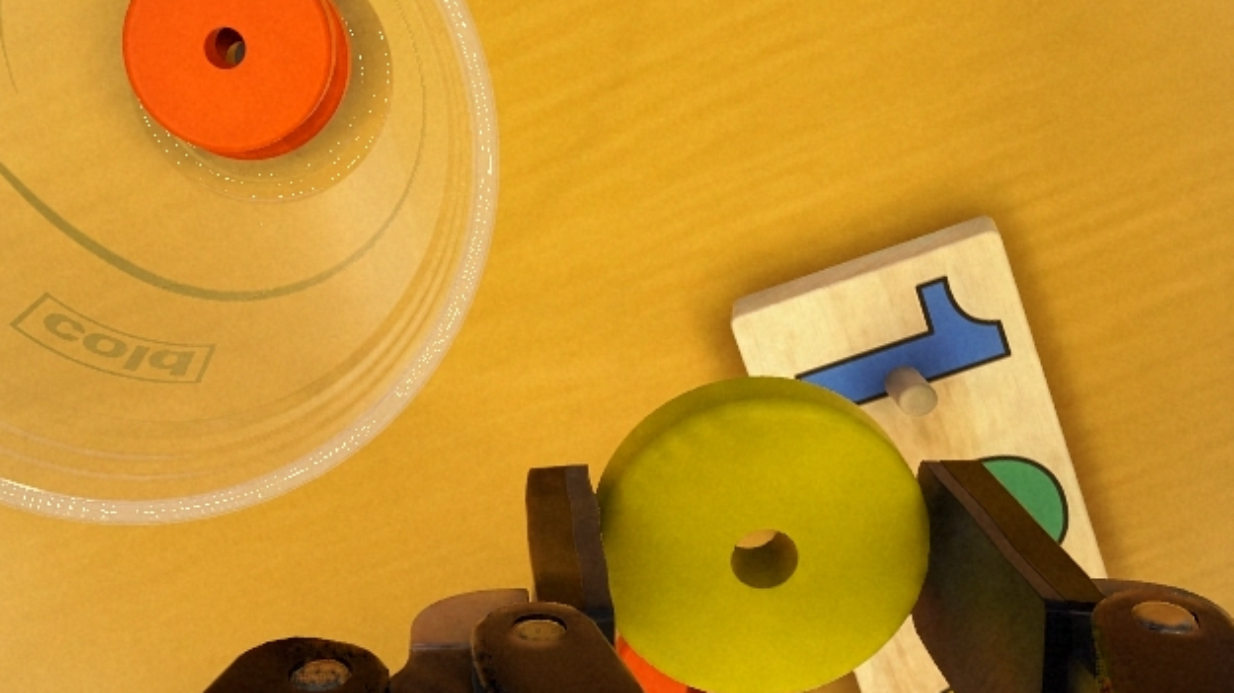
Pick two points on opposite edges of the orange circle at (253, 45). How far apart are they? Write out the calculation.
True span ~ 3.8 cm
Endpoints: (122, 45), (335, 45)
Span in pixels = 335 - 122 = 213 px
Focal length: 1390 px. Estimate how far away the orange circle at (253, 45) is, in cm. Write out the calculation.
Depth = focal length * true span / span in pixels = 1390 * 3.8 / 213 = 24.8 cm
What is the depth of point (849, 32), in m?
0.267
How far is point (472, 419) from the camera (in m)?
0.285
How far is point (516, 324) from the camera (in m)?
0.281
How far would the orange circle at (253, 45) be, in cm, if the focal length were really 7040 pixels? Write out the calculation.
Depth = focal length * true span / span in pixels = 7040 * 3.8 / 213 = 125.6 cm
